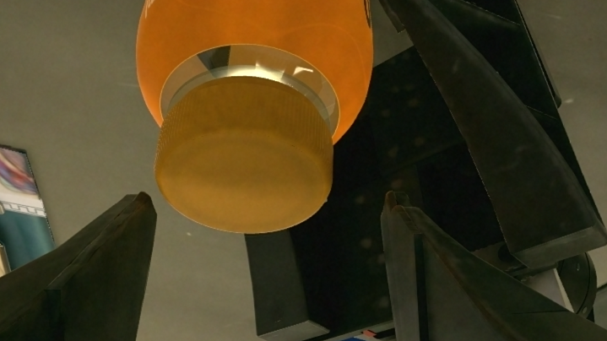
Operator: Which is at less depth: the surface at (539, 136) or the orange bottle cap near (276, 182)?
Robot: the orange bottle cap near (276, 182)
Operator: Which is at less depth: the surface at (170, 288) or the surface at (123, 27)?
Robot: the surface at (123, 27)
Operator: Which is at less depth: the surface at (382, 253) or the surface at (179, 213)?
Robot: the surface at (382, 253)
Operator: I'd like the distance from the camera to the surface at (363, 85). Give it in centimetres.
Robot: 15.0 centimeters
Operator: how far away is the surface at (363, 85) from the orange bottle cap near (276, 182)
Give it in centimetres.
Robot: 3.6 centimeters
Operator: What's the distance to the surface at (479, 123) from the camera position, in centimetres?
Robot: 16.7 centimeters
Operator: Estimate the distance that separates the surface at (179, 213) and the surface at (382, 253). Give it in centimetres.
Robot: 26.5 centimeters
